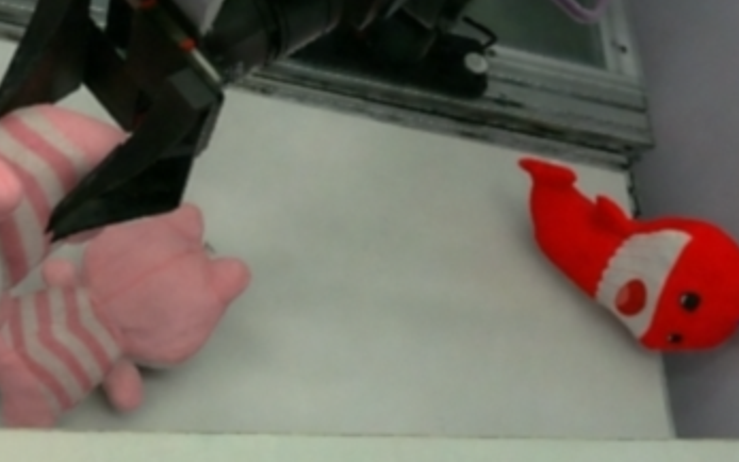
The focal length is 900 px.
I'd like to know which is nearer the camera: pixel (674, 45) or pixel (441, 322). That would be pixel (441, 322).
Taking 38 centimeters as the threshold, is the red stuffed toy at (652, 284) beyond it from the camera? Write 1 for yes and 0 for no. 1
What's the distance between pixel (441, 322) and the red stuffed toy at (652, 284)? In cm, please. Best guess: 17.5 centimeters.
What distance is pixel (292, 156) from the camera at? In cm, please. That's 81.3 centimeters.
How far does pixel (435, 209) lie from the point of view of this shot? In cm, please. Estimated at 83.7 centimeters.
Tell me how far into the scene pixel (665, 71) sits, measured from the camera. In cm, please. I'd say 99.3 centimeters.
